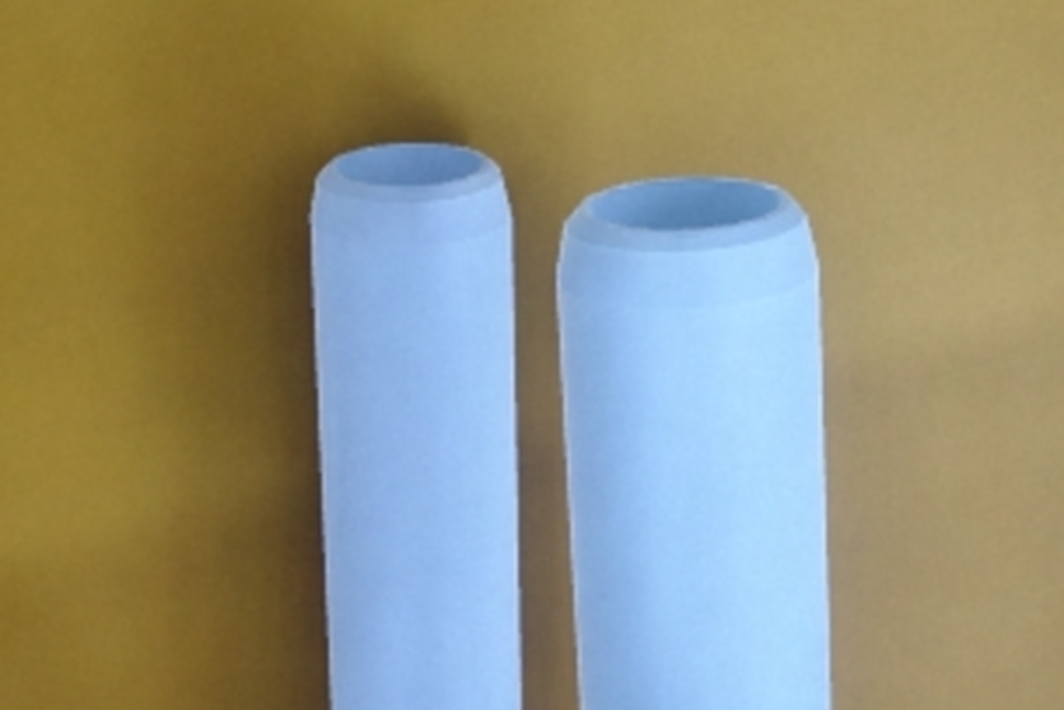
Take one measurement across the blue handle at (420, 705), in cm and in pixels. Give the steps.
Real span ≈ 1.3 cm
Opposite edges: (332, 709), (521, 701)
Apparent span = √((521 − 332)² + (709 − 701)²) = 189 px
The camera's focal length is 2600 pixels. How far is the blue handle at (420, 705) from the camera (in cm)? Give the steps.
Depth = focal length × real span / apparent span = 2600 × 1.3 / 189 = 17.9 cm
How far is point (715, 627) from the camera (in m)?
0.133
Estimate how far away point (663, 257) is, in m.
0.127
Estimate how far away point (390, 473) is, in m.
0.173
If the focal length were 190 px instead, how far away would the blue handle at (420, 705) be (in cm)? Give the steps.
Depth = focal length × real span / apparent span = 190 × 1.3 / 189 = 1.3 cm
